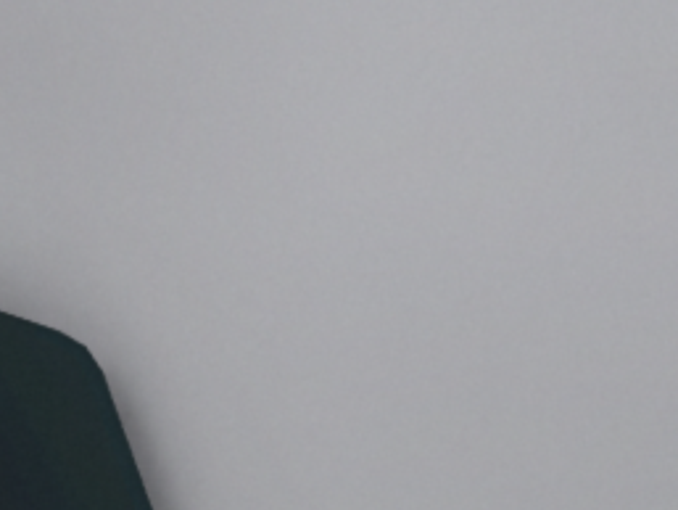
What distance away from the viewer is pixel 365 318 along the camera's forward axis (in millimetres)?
948

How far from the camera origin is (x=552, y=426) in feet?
3.090

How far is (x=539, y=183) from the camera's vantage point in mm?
959

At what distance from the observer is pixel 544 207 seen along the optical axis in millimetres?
958

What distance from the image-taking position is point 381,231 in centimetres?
95.4

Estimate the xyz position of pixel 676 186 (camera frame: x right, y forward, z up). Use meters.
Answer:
(0.048, 0.960, 0.010)

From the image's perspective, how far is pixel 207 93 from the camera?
963 millimetres

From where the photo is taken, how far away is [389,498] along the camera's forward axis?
935 mm

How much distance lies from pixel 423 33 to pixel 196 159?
0.039m

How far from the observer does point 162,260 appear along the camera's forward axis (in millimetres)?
950

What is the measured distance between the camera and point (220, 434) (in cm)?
93.8

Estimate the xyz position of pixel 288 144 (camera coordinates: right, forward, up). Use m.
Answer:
(-0.007, 0.960, 0.016)

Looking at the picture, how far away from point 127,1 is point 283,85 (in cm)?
2.6

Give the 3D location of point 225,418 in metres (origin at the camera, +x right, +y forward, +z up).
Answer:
(-0.016, 0.939, -0.023)

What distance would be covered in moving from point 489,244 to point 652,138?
0.030 meters
